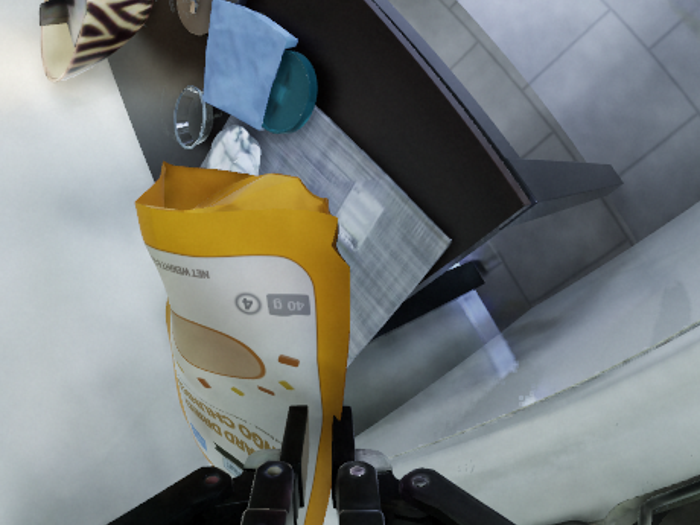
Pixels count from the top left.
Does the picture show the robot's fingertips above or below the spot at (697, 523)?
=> Above.
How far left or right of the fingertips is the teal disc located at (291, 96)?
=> Left by 4.3 centimeters.
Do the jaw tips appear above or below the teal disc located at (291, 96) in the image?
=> Below.
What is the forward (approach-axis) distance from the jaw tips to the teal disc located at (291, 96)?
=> 39.8 centimeters.
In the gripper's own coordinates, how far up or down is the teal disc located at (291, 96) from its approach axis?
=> Up by 16.3 centimeters.
